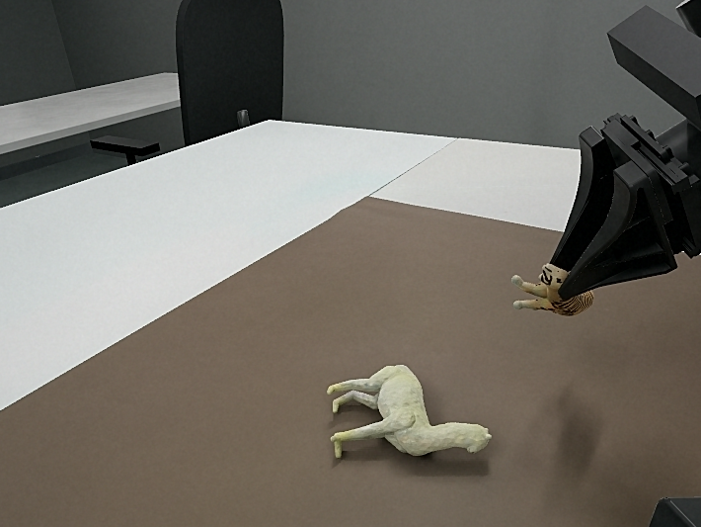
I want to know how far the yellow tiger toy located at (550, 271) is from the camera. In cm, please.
approximately 43.3 centimeters
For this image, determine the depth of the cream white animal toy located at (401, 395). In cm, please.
approximately 47.3 centimeters
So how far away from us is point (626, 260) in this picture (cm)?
approximately 40.1 centimeters
